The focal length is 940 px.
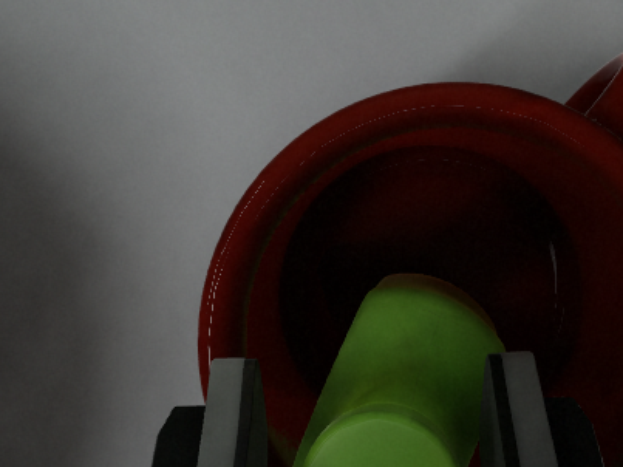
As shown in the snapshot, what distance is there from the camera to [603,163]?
0.529 ft

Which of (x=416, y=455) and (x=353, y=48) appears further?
(x=353, y=48)

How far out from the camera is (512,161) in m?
0.219

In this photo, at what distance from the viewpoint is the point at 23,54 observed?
0.249 m

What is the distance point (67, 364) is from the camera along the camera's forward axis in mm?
252

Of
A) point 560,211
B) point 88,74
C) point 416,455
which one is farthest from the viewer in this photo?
point 88,74

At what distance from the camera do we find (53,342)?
25.2 centimetres

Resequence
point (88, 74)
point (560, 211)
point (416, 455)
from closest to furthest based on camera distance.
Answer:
point (416, 455)
point (560, 211)
point (88, 74)

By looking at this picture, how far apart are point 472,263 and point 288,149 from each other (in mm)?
93

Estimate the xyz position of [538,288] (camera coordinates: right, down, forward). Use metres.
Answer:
(0.059, 0.014, 0.241)

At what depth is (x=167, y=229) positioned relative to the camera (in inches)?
9.79

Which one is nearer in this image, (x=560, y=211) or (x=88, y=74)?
(x=560, y=211)

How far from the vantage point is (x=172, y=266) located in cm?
24.9

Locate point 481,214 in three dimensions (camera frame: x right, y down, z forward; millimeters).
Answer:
(44, -5, 241)

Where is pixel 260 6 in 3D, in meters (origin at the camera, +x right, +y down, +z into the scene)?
(-0.013, -0.059, 0.245)

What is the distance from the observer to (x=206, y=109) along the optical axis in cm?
24.7

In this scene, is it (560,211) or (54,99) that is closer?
(560,211)

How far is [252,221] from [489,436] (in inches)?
2.21

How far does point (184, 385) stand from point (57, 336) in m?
0.036

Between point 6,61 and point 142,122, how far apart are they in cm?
3.9

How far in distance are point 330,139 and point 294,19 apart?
9.1 cm

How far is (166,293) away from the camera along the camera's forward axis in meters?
0.249

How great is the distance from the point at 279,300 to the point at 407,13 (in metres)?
0.082
